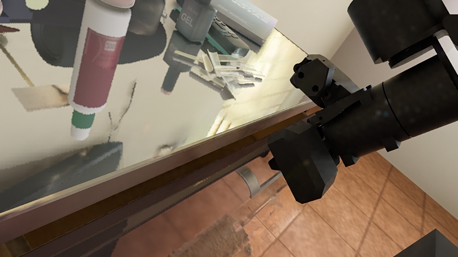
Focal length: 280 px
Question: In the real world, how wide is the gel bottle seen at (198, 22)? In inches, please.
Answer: 1.5 inches, roughly.

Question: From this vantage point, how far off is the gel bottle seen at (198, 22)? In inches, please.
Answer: 13.1 inches from the camera.

